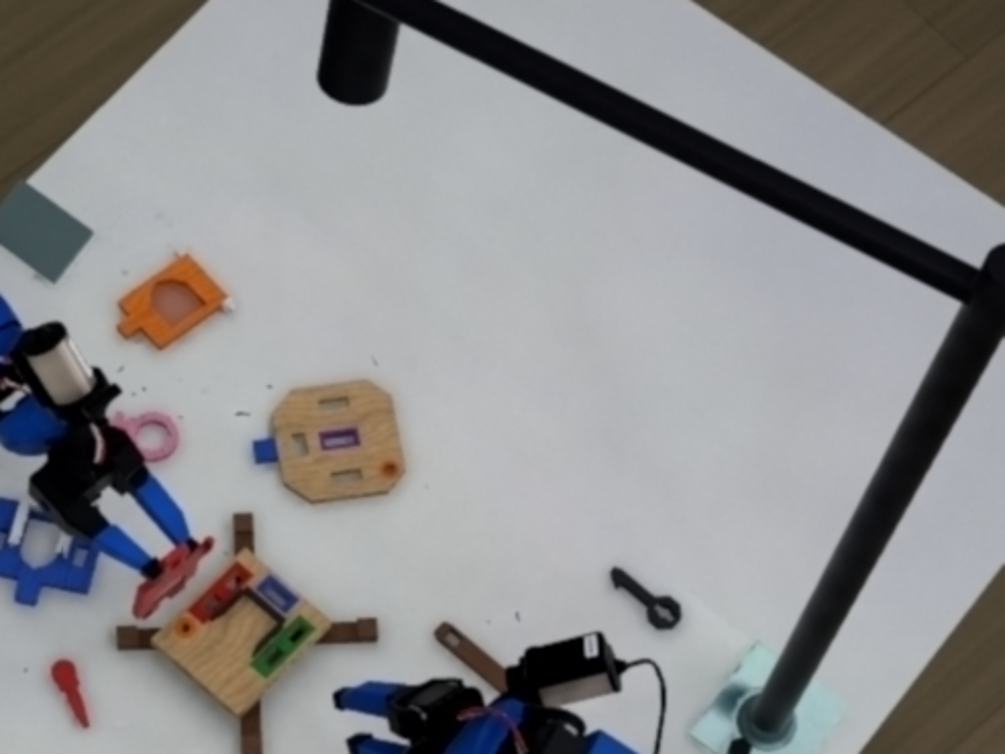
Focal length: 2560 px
<question>What gripper opening do I need for the wooden octagonal panel?</question>
<answer>About 0.10 m.</answer>
<question>depth of the key bar</question>
<answer>About 1.73 m.</answer>
<question>How far does the red wall at (176,577) lie from the point of view of this shot?</question>
<answer>About 1.65 m.</answer>
